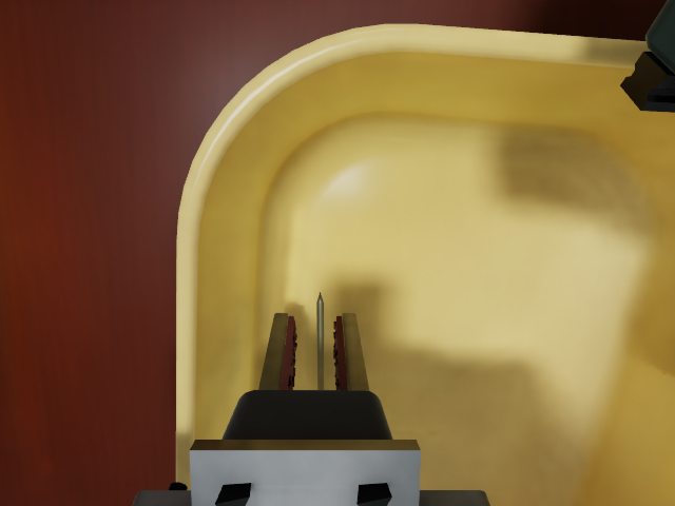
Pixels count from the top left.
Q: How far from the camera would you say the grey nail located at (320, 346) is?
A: 15.2 cm
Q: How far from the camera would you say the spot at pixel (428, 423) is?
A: 16.3 cm
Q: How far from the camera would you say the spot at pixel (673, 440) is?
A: 12.5 cm
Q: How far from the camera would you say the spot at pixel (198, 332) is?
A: 9.4 cm
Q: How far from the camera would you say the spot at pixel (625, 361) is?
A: 14.4 cm
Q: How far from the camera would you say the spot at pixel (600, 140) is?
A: 12.7 cm
